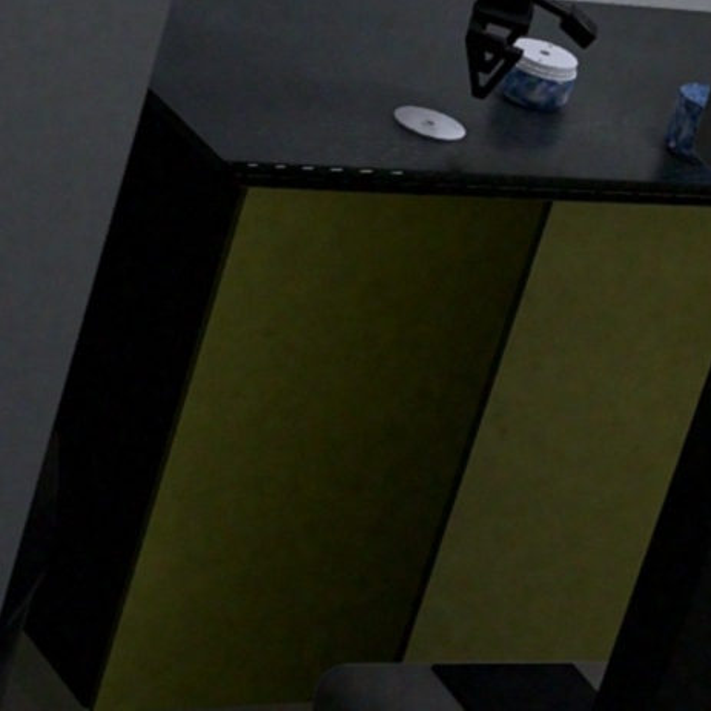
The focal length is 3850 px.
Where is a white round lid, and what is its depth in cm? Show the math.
Position in the image: (421, 117)
Opposite edges: (394, 114), (465, 132)
Size in the image = √((465 - 394)² + (132 - 114)²) = 73 px
True size ≈ 8.4 cm
Distance = focal length × true size / size in the image = 3850 × 8.4 / 73 = 443.0 cm
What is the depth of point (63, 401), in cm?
452.7
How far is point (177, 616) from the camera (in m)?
4.463
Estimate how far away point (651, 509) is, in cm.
479.3
